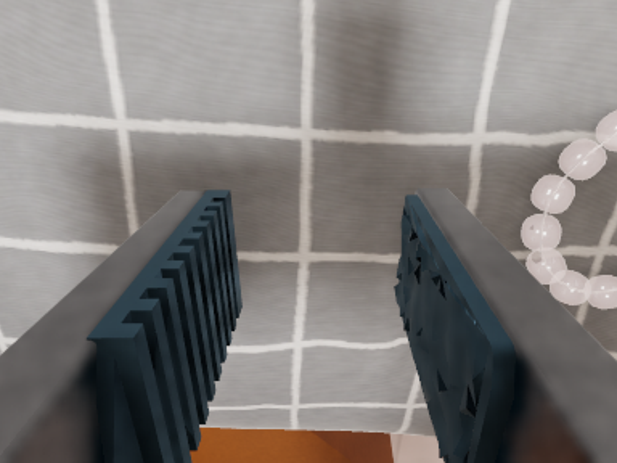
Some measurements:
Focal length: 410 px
How far are point (200, 195) and the pale pink bead bracelet located at (616, 129) from each other, in millimetres? Answer in JSON.
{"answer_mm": 108}

From where this photo was taken, how far away is the pale pink bead bracelet located at (616, 129), in millimetres? Answer in JSON.
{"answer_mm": 105}

please estimate depth for point (481, 246)
I need it in millimetres. Answer in JSON.
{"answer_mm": 50}

How far is point (604, 439) from me, looking through this camera, in millimetres? Answer in JSON.
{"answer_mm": 25}

What's the distance to point (224, 449) from the camera position, in millimetres? Answer in JSON.
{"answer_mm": 559}

Is point (102, 372) nearer the camera than point (200, 195) is? Answer in JSON.
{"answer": true}

